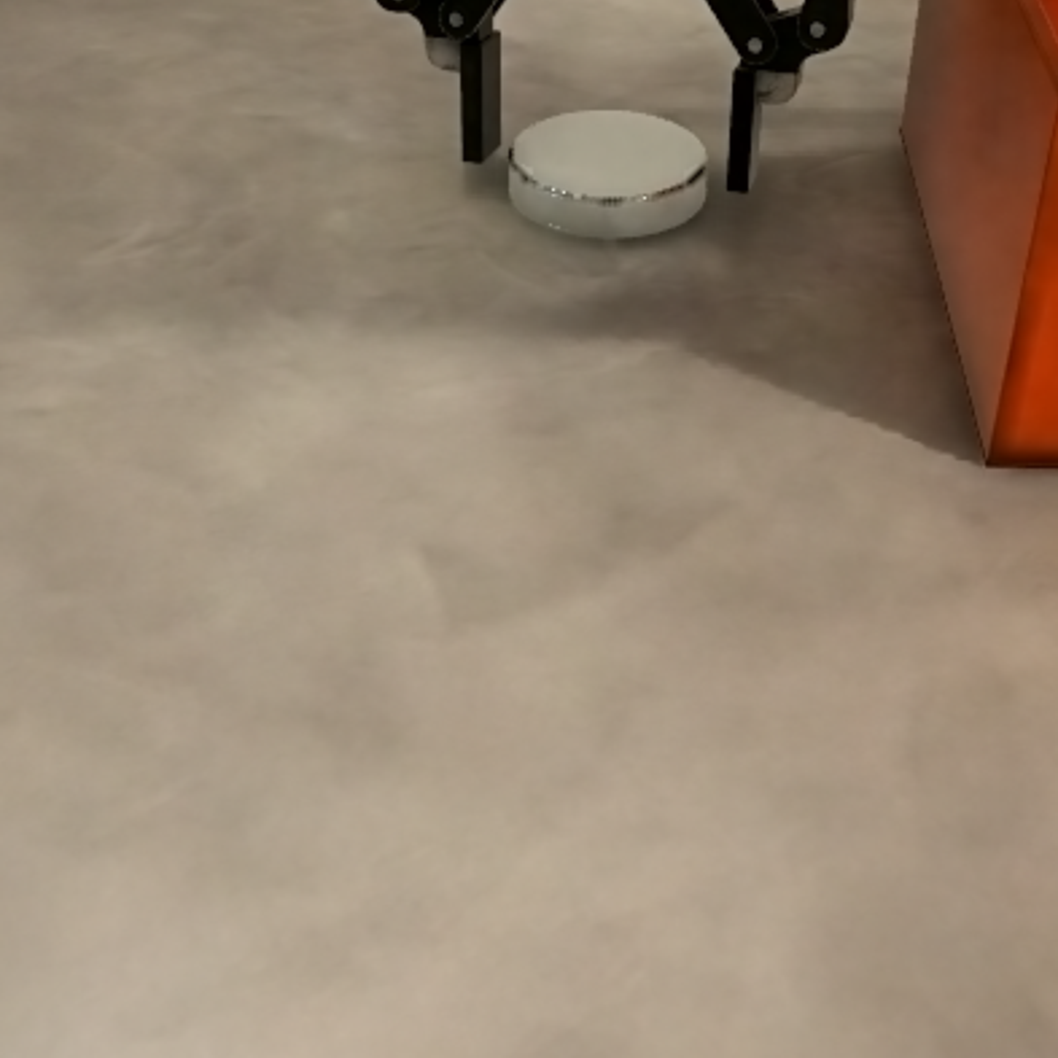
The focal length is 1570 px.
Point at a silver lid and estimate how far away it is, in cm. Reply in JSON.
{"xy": [612, 160], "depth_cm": 49.4}
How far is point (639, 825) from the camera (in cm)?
31.0
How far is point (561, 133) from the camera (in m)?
0.507
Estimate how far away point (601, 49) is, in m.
0.593
